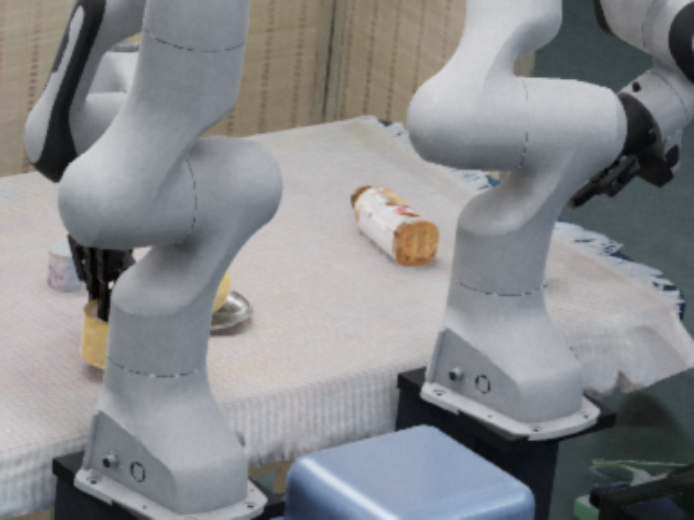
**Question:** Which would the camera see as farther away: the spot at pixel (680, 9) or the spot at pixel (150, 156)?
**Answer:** the spot at pixel (680, 9)

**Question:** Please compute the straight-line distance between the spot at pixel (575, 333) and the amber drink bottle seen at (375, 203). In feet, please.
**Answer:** 1 ft

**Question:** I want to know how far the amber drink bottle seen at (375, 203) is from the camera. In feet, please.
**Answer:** 15 ft

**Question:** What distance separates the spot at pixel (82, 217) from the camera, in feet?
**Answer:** 12 ft

